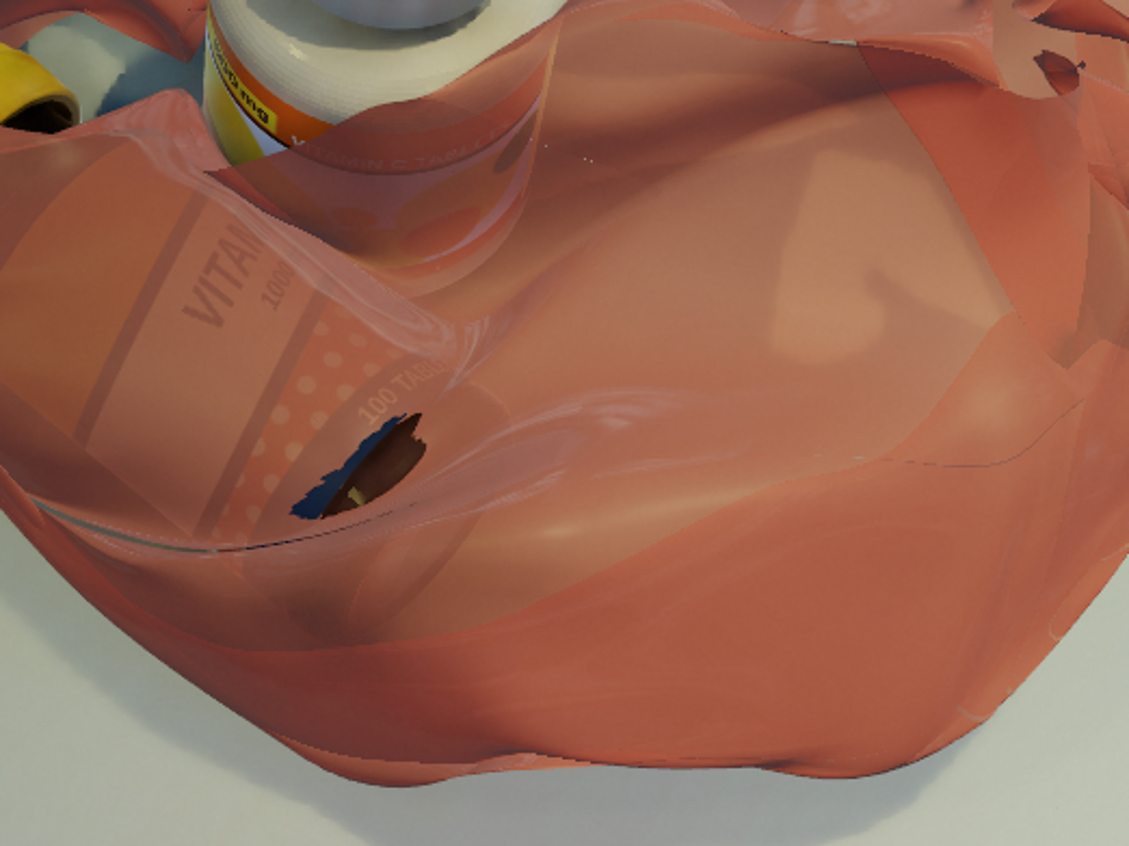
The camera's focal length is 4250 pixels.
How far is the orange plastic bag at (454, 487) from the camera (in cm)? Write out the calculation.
True span ≈ 10.5 cm
Endpoints: (447, 84), (460, 776)
Span in the image = sqrt((460 - 447)^2 + (776 - 84)^2) = 692 px
Depth = focal length * true span / span in the image = 4250 * 10.5 / 692 = 64.5 cm
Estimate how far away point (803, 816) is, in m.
0.68
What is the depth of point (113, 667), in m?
0.69
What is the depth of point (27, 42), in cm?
72.7
